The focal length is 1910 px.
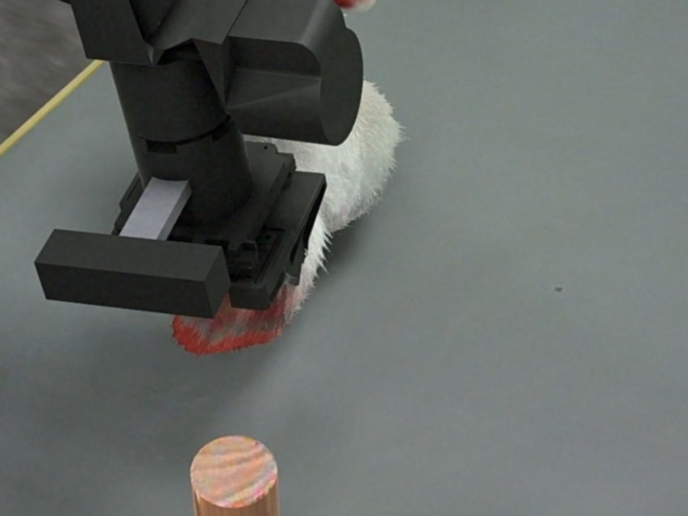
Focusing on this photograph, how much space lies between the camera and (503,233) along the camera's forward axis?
1.200 meters

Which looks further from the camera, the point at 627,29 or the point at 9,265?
the point at 627,29

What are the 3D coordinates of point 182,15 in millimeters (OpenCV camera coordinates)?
(-77, -116, 913)

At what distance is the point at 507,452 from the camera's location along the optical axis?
3.582 ft

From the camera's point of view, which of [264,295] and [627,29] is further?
[627,29]

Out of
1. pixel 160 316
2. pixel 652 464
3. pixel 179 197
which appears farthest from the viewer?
pixel 160 316

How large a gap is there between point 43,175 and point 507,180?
299mm

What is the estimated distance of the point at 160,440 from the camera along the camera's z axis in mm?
1098

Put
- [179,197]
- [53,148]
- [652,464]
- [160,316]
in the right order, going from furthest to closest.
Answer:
[53,148], [160,316], [652,464], [179,197]

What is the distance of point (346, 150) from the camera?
111.4cm

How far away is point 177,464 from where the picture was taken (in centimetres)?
108.7

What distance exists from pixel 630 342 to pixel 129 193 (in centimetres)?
31.8

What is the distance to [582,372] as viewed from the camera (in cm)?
112.9

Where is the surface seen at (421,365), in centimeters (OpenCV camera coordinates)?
(4.6, 6.4, 113.2)

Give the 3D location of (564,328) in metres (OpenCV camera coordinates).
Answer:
(0.132, 0.042, 1.150)

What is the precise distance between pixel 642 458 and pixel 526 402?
75 mm

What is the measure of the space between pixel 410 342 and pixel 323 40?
11.74 inches

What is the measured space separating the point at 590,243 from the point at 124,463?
0.324m

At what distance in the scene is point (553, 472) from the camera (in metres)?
1.083

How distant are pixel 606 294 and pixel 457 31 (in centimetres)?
25.0

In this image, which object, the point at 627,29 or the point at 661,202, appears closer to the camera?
the point at 661,202

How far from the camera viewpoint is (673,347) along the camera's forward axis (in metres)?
1.141

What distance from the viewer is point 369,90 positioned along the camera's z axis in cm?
115.3
